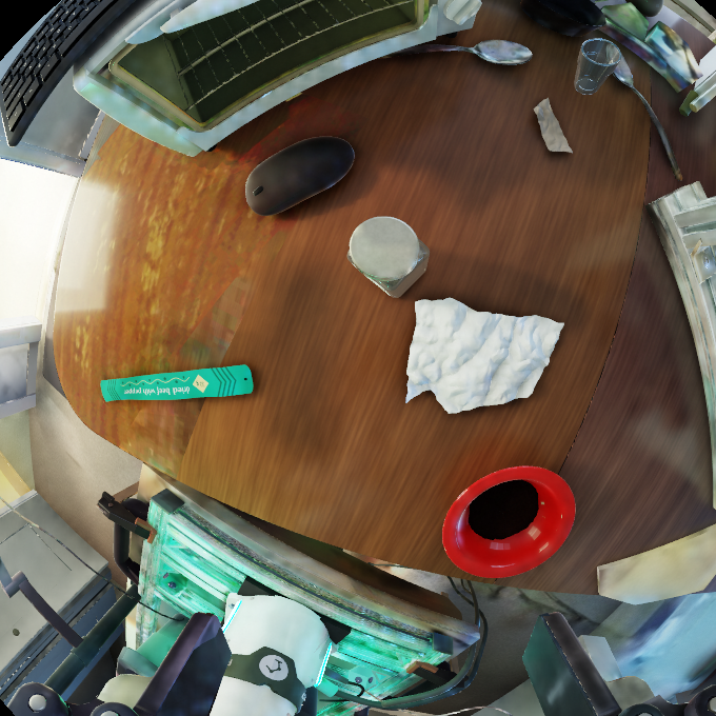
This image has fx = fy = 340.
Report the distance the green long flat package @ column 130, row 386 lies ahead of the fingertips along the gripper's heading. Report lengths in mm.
285 millimeters
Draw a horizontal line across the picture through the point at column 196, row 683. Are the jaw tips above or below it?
Above
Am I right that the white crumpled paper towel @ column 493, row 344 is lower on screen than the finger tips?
No
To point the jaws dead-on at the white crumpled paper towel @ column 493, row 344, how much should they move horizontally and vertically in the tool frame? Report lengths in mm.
Right by 107 millimeters and up by 73 millimeters
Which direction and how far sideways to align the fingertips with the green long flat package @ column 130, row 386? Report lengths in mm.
Left by 323 millimeters
